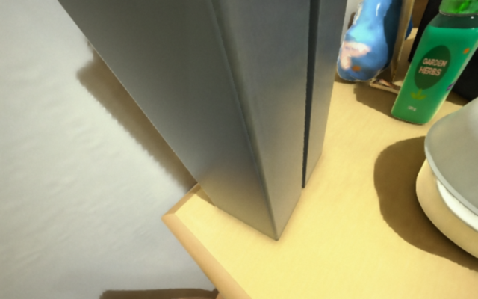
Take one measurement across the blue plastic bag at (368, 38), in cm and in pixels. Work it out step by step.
True size ≈ 10.8 cm
Edges: (345, 33), (394, 44)
Apparent size = √((394 − 345)² + (44 − 33)²) = 50 px
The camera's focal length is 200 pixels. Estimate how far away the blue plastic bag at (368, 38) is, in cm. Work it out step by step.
Distance from the camera = focal length × true size / apparent size = 200 × 10.8 / 50 = 43.2 cm
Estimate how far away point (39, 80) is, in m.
0.20
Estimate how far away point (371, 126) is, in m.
0.40
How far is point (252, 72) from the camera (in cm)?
10.4
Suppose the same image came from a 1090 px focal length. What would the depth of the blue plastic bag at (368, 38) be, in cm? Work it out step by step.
Distance from the camera = focal length × true size / apparent size = 1090 × 10.8 / 50 = 235.4 cm
